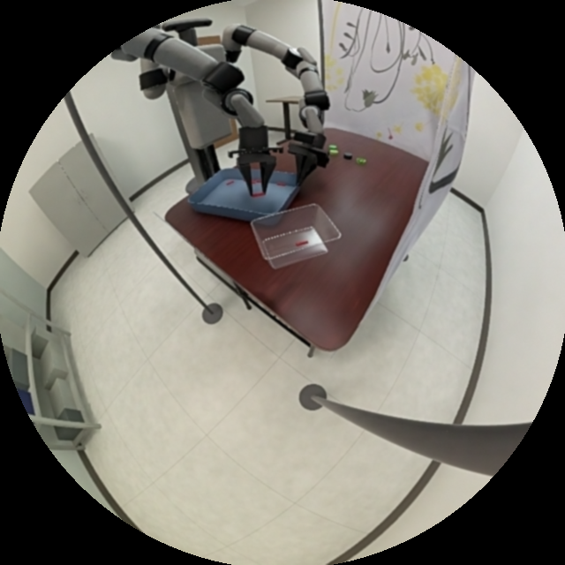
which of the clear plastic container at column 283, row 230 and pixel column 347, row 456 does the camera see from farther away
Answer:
pixel column 347, row 456
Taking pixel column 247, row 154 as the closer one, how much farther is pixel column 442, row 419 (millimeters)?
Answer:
367
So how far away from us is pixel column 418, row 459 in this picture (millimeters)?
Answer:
574
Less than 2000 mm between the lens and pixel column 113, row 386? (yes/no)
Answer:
Yes
